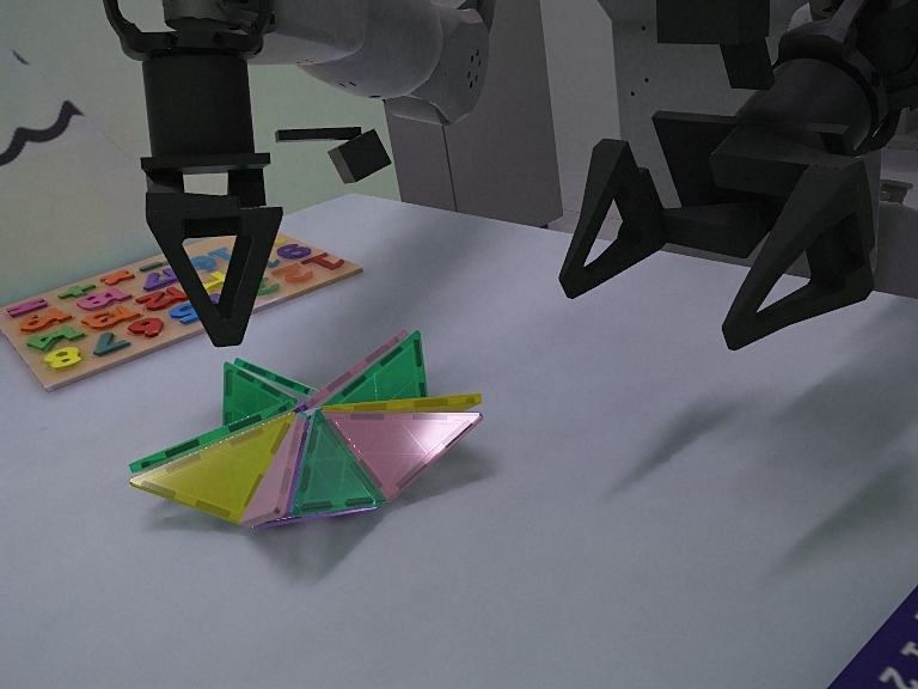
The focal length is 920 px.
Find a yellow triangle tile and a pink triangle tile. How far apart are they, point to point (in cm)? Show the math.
Yellow triangle tile: pixel (213, 474), depth ≈ 52.0 cm
Pink triangle tile: pixel (407, 447), depth ≈ 51.3 cm
Gap in the image plane ≈ 11.1 cm
Depth gap = 52.0 - 51.3 = 0.7 cm
Straight-line distance = √(gap in the image plane² + depth gap²) = √(11.1² + 0.7²) = 11.1 cm
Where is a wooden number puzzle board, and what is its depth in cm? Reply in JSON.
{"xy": [150, 313], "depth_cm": 83.0}
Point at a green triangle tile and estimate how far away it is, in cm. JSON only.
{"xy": [275, 377], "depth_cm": 58.7}
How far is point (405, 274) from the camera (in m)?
0.84
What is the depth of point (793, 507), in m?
0.46
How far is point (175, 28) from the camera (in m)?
0.52
